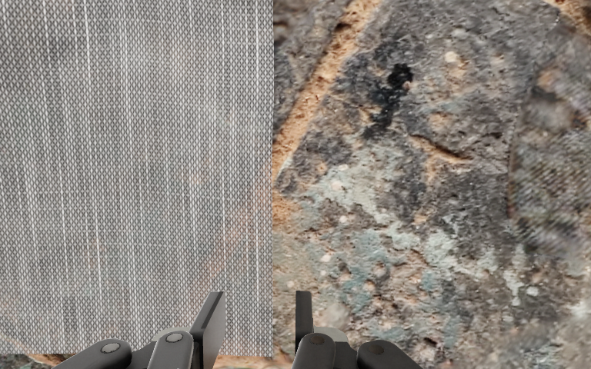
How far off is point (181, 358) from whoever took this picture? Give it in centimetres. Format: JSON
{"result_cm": 10.4}
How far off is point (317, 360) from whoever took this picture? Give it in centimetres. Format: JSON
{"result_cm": 10.4}
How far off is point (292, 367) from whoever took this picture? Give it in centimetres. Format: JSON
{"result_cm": 10.2}
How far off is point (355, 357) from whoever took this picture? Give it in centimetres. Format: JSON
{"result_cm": 11.3}
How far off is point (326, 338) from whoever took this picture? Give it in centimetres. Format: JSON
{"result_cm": 11.6}
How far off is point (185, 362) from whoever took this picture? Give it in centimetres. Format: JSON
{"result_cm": 10.3}
